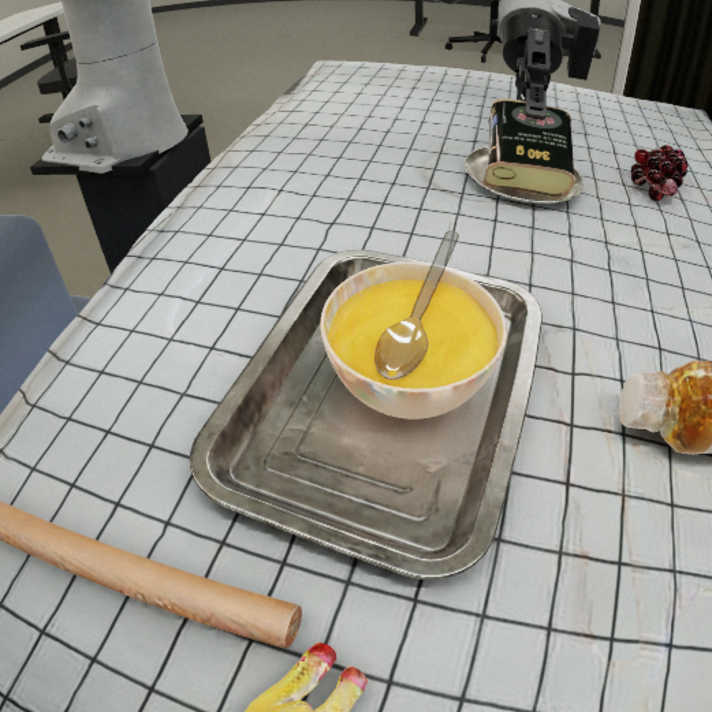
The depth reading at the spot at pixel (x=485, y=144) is 25.8 in.
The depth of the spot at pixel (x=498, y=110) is 21.4 in.
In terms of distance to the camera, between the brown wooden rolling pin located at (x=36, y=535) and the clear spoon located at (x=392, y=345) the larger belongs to the clear spoon.
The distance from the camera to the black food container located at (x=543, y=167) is 20.2 in.
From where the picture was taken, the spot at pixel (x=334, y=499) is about 12.6 in away.
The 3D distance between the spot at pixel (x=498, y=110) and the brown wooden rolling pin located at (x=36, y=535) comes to 22.4 in.
